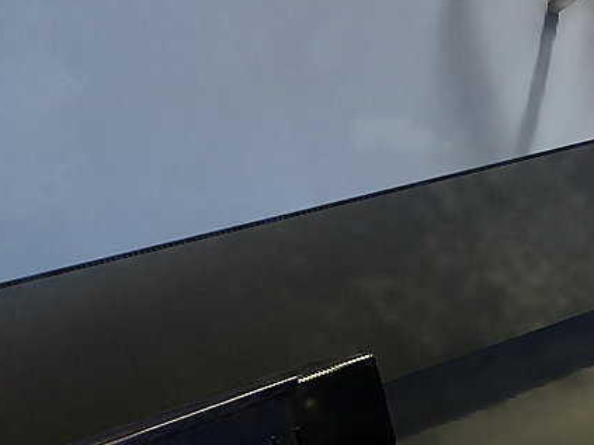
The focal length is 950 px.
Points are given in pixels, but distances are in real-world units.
Pixel column 143, row 21 lies at a distance from pixel column 510, row 309 of about 536 mm.
Pixel column 510, row 309 is at a depth of 833 mm.
In the comparison between pixel column 143, row 21 and pixel column 535, row 89, the closer to the camera is pixel column 143, row 21.
The range from the camera to pixel column 384, row 235 is 791 mm.
The distance between the lens and pixel column 231, row 188 is 386 mm.
From the camera's viewpoint, the farther of pixel column 301, row 134 and pixel column 593, row 111 is pixel column 593, row 111.
The Euclidean distance from pixel column 593, row 111 to pixel column 535, row 89 measures 35 mm.
